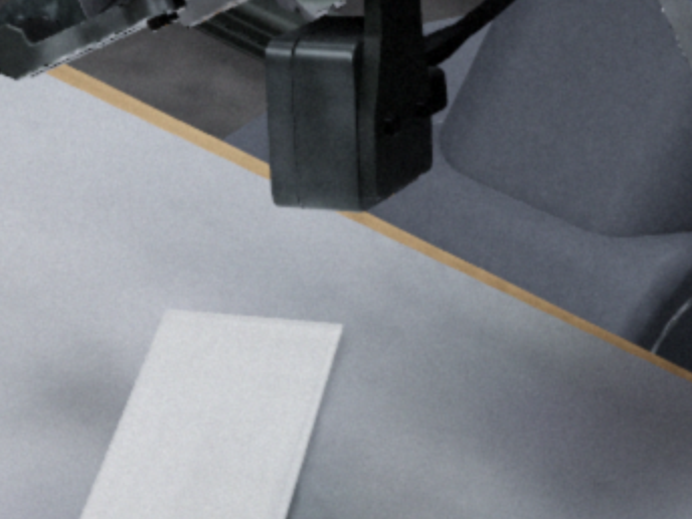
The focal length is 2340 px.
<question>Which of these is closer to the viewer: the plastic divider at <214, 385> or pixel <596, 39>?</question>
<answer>Pretty sure it's the plastic divider at <214, 385>.</answer>
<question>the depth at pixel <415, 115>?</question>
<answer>570 millimetres.</answer>
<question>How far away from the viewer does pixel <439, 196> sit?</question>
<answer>Close to 1269 millimetres.</answer>
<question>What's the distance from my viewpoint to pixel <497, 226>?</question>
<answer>Close to 1248 millimetres.</answer>
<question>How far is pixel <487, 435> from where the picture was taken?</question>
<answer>Roughly 660 millimetres from the viewpoint.</answer>
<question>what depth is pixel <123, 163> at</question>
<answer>Roughly 769 millimetres from the viewpoint.</answer>
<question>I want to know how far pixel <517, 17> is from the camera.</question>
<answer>Estimated at 1284 millimetres.</answer>
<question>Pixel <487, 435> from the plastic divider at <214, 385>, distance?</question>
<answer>That's roughly 80 millimetres.</answer>
